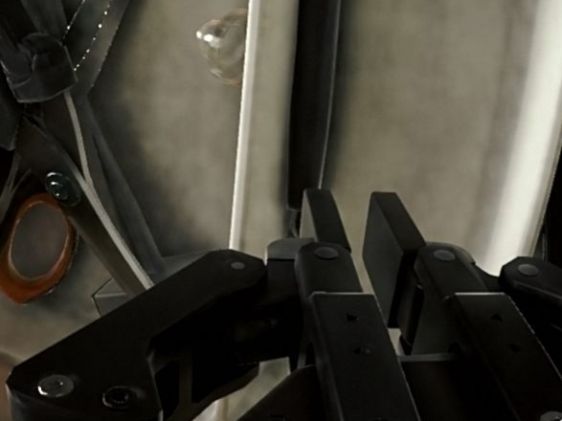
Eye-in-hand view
Comparing how far the point at <471, 410> and the black handled utensil at <306, 142> are from the camera, the nearer is the point at <471, 410>.
In camera coordinates, the point at <10, 293> has a depth of 30.0 centimetres.
The estimated depth of the point at <85, 249> from the camera is 30.3 centimetres.
The point at <534, 391> sits 8.2 centimetres from the camera.
In camera coordinates, the point at <382, 46> has a depth of 22.1 centimetres.
The point at <347, 13> sits 22.0 centimetres from the camera.
The range from the camera to the point at <294, 75> is 22.2 centimetres.
